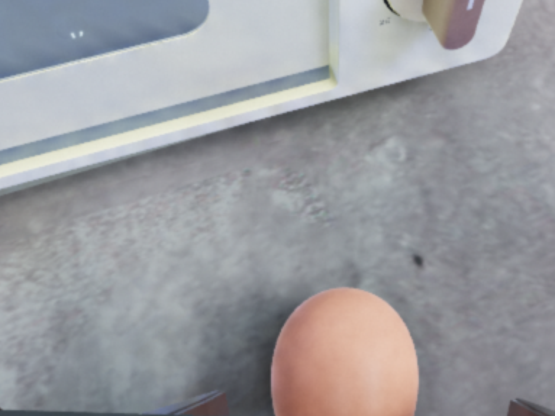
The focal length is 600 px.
Q: Tell me how far into the scene the brown egg located at (319, 348) sits, measured from the camera.
A: 15.8 cm
Q: Tell me how far into the scene point (207, 367) sits, measured from the camera.
A: 20.0 cm
Q: Tell me how far into the scene point (512, 361) sits, measured from the camera.
A: 19.2 cm
Q: Tell me how far into the scene point (323, 163) sits, measured from the camera.
A: 23.0 cm
